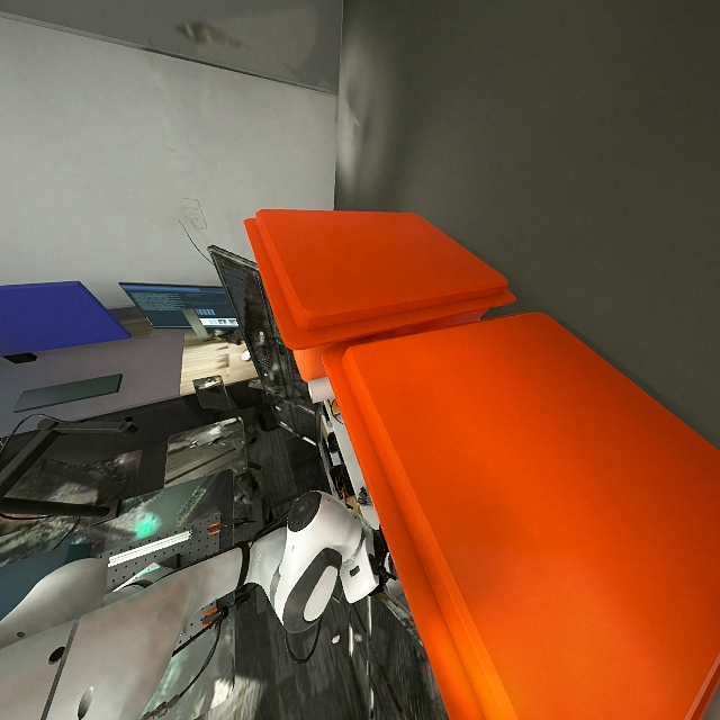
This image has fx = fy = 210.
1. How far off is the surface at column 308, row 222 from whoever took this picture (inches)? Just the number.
16.6
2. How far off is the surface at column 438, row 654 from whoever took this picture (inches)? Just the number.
5.8
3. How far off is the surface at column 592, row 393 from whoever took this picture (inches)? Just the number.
11.4
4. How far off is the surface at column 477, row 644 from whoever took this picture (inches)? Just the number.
5.4
